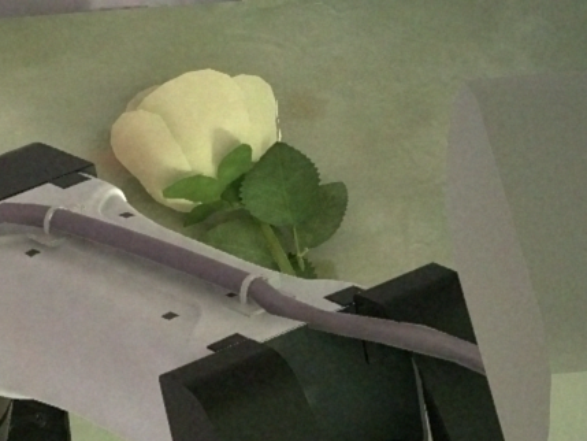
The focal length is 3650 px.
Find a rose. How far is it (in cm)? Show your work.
Pixel: (182, 121)
Edge pixels: (154, 85), (315, 246)
Size in pixels = √((315 - 154)² + (246 - 85)²) = 228 px
True size ≈ 9.8 cm
Depth = focal length · true size / size in pixels = 3650 · 9.8 / 228 = 156.9 cm
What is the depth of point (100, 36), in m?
1.670
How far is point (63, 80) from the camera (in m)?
1.650
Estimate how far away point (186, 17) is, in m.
1.681
